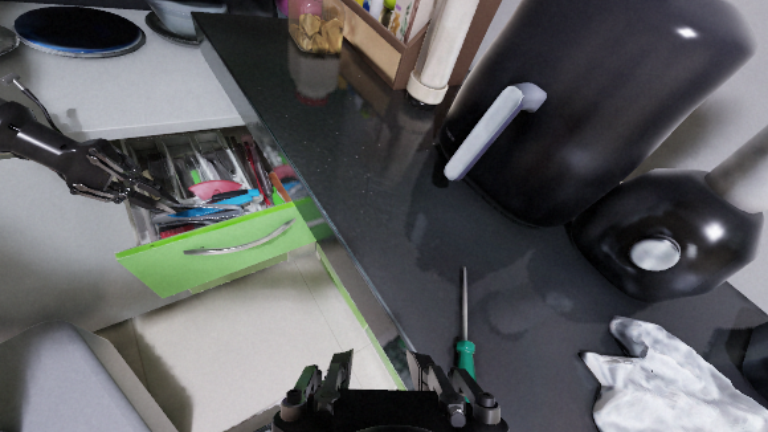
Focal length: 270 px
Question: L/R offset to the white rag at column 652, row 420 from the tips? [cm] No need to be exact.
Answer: Right 28 centimeters

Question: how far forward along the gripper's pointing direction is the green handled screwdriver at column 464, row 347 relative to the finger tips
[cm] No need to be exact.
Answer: Around 5 centimeters

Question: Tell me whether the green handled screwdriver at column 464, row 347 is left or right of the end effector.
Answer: Right

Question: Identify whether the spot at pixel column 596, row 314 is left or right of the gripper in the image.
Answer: Right

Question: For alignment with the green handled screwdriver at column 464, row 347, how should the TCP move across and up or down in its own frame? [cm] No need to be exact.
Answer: Right 9 centimeters; down 1 centimeter

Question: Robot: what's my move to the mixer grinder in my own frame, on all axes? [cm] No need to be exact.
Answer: Right 39 centimeters; up 13 centimeters; forward 8 centimeters

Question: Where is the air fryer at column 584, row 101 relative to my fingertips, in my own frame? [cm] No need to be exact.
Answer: Right 23 centimeters; up 25 centimeters; forward 6 centimeters

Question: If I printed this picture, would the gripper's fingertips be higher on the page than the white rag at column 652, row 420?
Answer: Yes

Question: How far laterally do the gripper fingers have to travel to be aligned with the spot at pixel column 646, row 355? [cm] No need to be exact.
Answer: Right 32 centimeters

